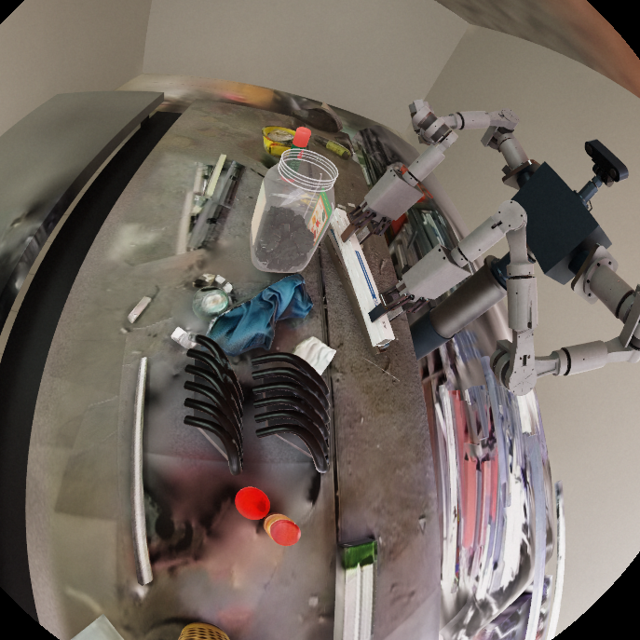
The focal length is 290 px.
[request] whether the red container near [249, 497] is farther from the viewer than the clear plastic jar near [281, 241]
Reply YES or NO.
[reply] NO
[request] Estimate the camera's range to the grey rod near [135, 496]. Report lengths in cm. Digits only.
[reply] 34.7
[request] Let me know the depth of the long white bar near [360, 270]. Report lengths in cm. Digits only.
[reply] 62.2
